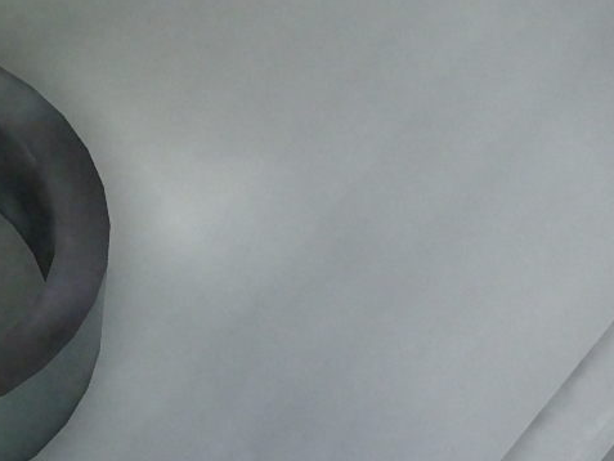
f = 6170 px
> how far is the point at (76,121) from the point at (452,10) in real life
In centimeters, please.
Roughly 4.6 centimeters in a straight line.
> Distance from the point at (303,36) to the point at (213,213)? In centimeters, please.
Close to 2.7 centimeters.
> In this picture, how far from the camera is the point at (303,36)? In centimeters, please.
Close to 68.8 centimeters.
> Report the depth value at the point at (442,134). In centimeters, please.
I'd say 68.1 centimeters.
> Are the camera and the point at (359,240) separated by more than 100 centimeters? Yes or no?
No
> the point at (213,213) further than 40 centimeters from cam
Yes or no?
Yes
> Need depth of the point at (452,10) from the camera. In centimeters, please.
The depth is 69.2 centimeters.
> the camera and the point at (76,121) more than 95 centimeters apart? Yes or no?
No
